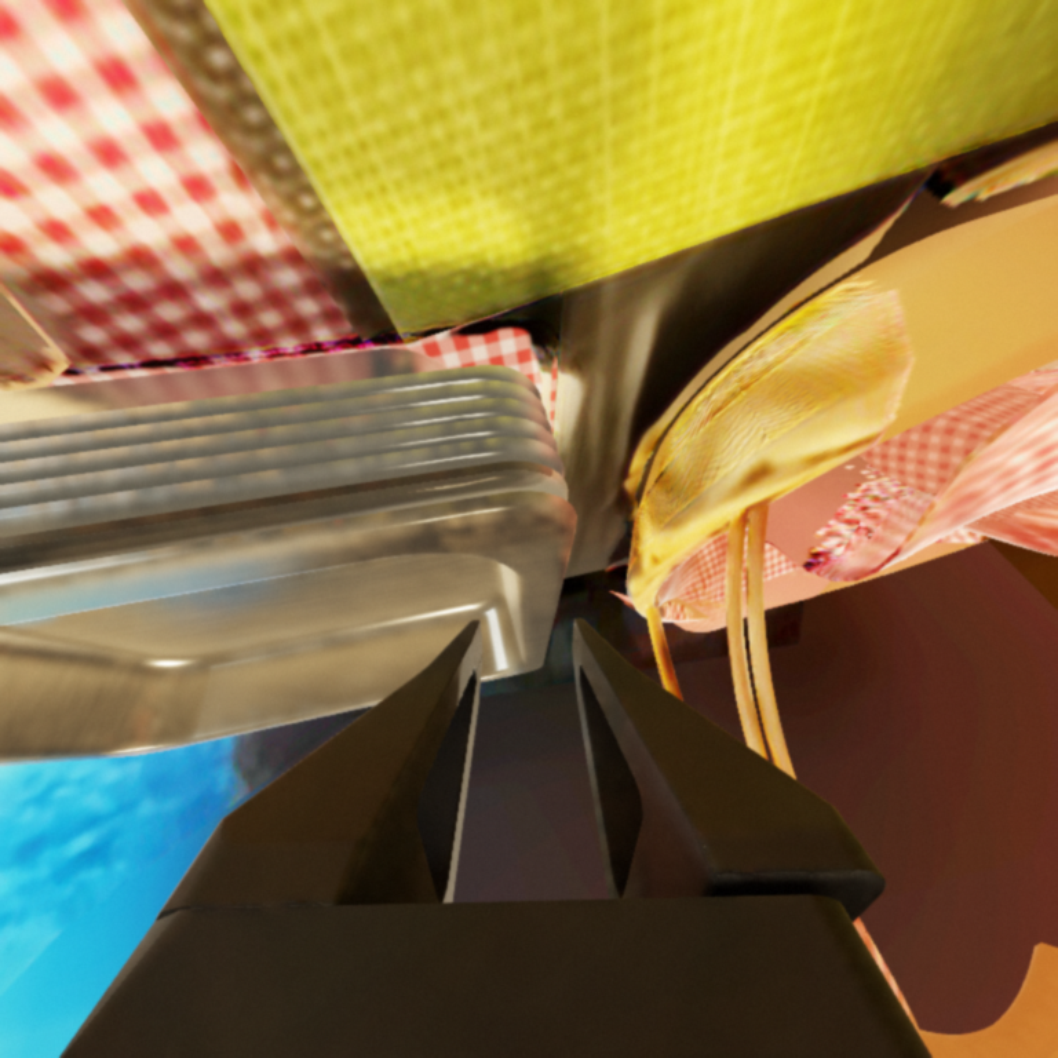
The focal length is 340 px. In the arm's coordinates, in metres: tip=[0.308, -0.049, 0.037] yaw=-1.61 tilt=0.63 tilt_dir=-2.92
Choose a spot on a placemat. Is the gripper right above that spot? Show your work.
Placemat: at (280, 190)
Going straight down, the gripper lands at: (518, 589)
Offset right in the picture: about -0.047 m
Offset up in the picture: about 0.083 m
Picture right, in the arm's axes = (cos(yaw), sin(yaw)) = (cos(-1.61), sin(-1.61)) = (-0.039, -0.999)
Picture up, in the arm's axes = (-sin(yaw), cos(yaw)) = (0.999, -0.039)
Move = offset right * picture right + offset up * picture up = -0.047 * (-0.039, -0.999) + 0.083 * (0.999, -0.039) = (0.085, 0.044) m
Target = tip + move = (0.308, -0.049) + (0.085, 0.044) = (0.393, -0.005) m
Distance to move = sqrt(0.085^2 + 0.044^2) = 0.096 m
Lined up (within 0.02 m)? 0.096 >= 0.02, so no
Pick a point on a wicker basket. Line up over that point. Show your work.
Wicker basket: at (818, 364)
Going straight down, the gripper lands at: (518, 589)
Offset right in the picture: about 0.118 m
Offset up in the picture: about 0.044 m
Picture right, in the arm's axes = (cos(yaw), sin(yaw)) = (cos(-1.61), sin(-1.61)) = (-0.039, -0.999)
Picture up, in the arm's axes = (-sin(yaw), cos(yaw)) = (0.999, -0.039)
Move = offset right * picture right + offset up * picture up = 0.118 * (-0.039, -0.999) + 0.044 * (0.999, -0.039) = (0.039, -0.120) m
Target = tip + move = (0.308, -0.049) + (0.039, -0.120) = (0.347, -0.169) m
Distance to move = sqrt(0.039^2 + (-0.120)^2) = 0.126 m
Lined up already (within 0.02 m)? 0.126 >= 0.02, so no
